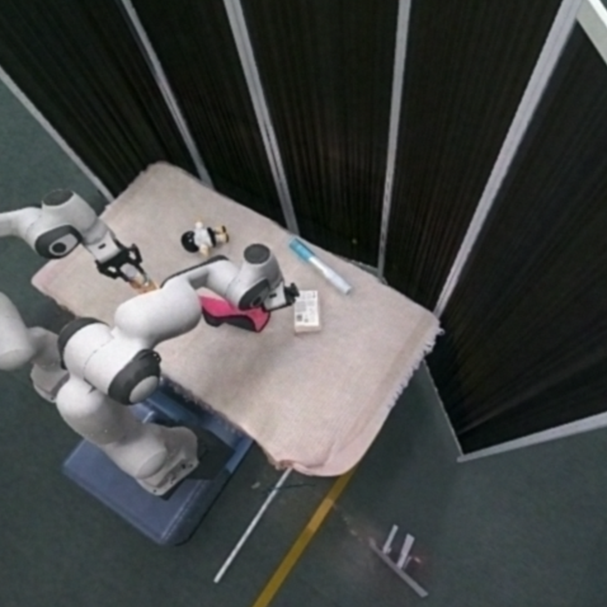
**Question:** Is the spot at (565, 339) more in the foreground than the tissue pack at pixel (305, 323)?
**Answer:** yes

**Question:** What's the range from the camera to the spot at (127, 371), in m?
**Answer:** 0.86 meters

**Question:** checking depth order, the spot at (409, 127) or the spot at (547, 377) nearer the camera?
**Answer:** the spot at (547, 377)

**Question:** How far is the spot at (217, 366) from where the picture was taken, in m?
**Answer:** 1.57 meters

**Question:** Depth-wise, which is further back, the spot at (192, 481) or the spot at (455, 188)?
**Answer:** the spot at (192, 481)

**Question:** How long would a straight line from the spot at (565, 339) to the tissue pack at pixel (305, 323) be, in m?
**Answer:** 0.89 meters

